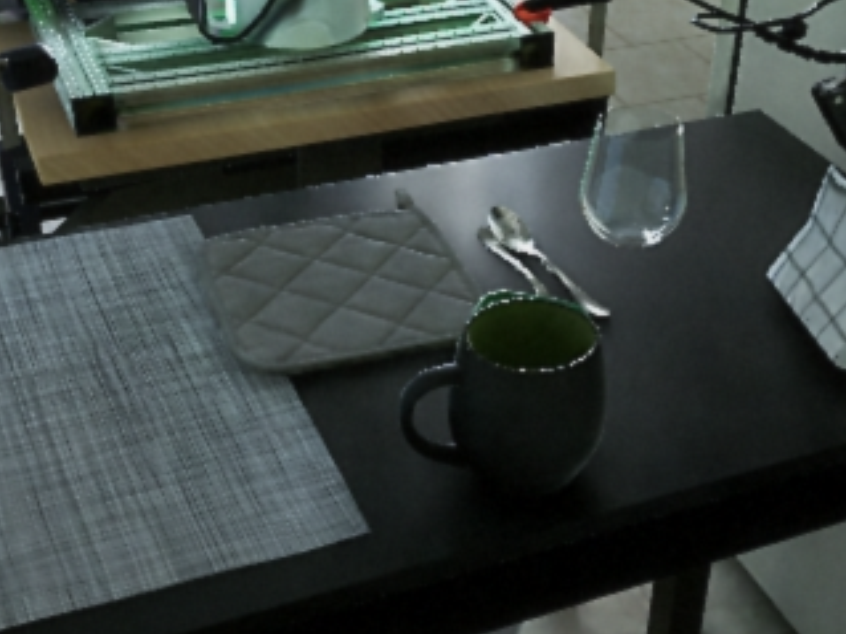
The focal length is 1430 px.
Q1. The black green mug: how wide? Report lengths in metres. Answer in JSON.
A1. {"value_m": 0.108}

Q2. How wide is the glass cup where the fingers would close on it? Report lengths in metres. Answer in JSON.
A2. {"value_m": 0.083}

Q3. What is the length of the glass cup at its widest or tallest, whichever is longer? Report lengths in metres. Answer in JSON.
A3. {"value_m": 0.122}

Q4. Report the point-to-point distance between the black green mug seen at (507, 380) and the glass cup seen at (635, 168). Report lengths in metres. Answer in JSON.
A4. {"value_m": 0.342}

